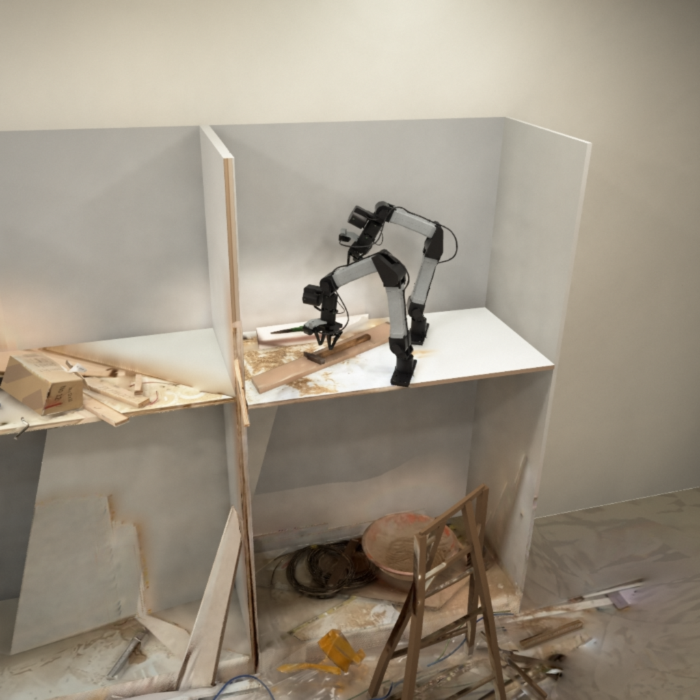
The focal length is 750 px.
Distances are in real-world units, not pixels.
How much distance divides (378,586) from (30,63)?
250.8 centimetres

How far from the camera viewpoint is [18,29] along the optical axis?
242.0cm

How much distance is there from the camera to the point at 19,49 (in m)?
2.444

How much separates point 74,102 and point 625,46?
2.159 m

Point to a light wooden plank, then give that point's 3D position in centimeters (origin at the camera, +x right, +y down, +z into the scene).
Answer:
(383, 333), at (13.5, -6.6, 305.9)

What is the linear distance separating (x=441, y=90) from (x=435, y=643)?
2201 millimetres

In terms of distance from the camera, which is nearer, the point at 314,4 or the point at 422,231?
the point at 314,4

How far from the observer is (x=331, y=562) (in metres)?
3.534

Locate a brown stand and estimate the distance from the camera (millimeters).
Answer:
(478,583), 2708 millimeters

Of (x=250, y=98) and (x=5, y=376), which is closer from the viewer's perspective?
(x=5, y=376)

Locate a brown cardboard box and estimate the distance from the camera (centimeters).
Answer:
[46, 386], 235.4 centimeters

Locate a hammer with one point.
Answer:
(338, 348)

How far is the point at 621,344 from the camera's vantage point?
372.5cm

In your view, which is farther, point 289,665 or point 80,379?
point 289,665

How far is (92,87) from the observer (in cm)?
255.4

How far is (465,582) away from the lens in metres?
3.433

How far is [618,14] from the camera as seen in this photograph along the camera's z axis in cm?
299.5

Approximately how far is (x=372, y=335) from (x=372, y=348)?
9.1cm

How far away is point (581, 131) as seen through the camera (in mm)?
3165

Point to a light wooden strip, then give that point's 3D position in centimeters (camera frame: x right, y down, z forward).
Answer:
(116, 415), at (-74.3, 21.0, 238.6)

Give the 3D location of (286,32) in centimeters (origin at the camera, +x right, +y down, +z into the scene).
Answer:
(-22.7, -112.7, 266.0)

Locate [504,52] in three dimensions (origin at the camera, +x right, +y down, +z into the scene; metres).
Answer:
(0.604, -1.159, 2.925)
